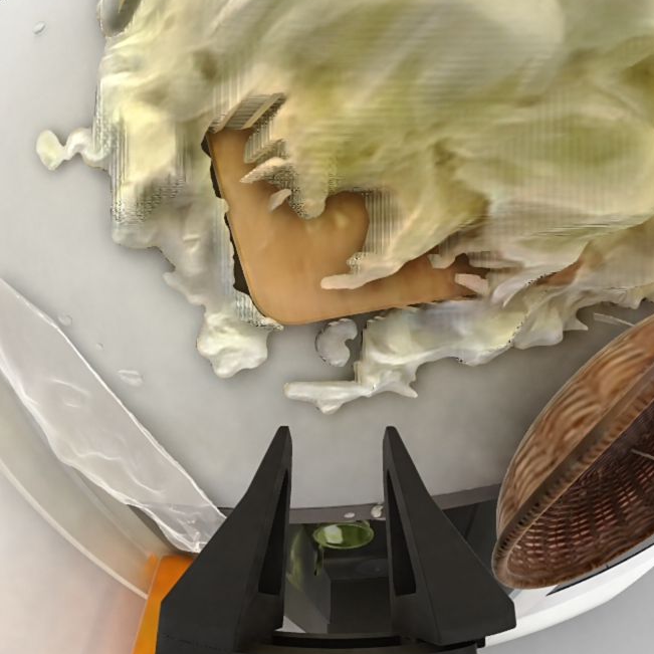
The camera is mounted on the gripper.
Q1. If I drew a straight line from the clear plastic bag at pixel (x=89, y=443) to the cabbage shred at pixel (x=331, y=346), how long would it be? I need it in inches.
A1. The distance from the clear plastic bag at pixel (x=89, y=443) to the cabbage shred at pixel (x=331, y=346) is 6.5 inches.

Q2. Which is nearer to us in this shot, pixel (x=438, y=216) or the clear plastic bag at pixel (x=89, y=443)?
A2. Of pixel (x=438, y=216) and the clear plastic bag at pixel (x=89, y=443), nearest the camera position is pixel (x=438, y=216).

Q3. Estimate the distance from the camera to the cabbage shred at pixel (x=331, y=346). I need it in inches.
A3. The cabbage shred at pixel (x=331, y=346) lies at roughly 5.7 inches from the camera.

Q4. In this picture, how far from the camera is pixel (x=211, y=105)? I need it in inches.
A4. The distance between the lens and pixel (x=211, y=105) is 3.1 inches.

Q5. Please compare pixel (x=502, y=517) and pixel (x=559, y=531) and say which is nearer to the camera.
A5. From the camera's viewpoint, the closer of pixel (x=502, y=517) and pixel (x=559, y=531) is pixel (x=502, y=517).

